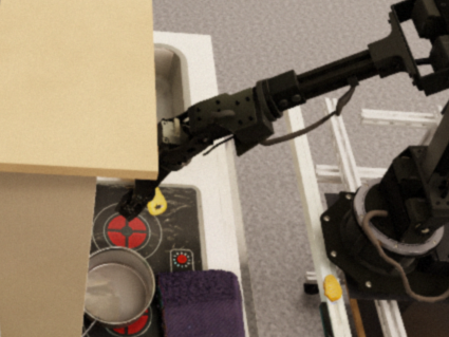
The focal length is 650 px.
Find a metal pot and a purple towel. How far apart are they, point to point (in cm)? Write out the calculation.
Metal pot: at (124, 277), depth ≈ 81.1 cm
Purple towel: at (191, 309), depth ≈ 77.9 cm
Offset across the image ≈ 8.7 cm
Depth offset = 81.1 − 77.9 = 3.2 cm
Straight-line distance = √(offset across the image² + depth offset²) = √(8.7² + 3.2²) = 9.3 cm
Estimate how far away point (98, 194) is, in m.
0.892
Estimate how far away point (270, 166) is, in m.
1.800
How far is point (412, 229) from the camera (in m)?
0.764
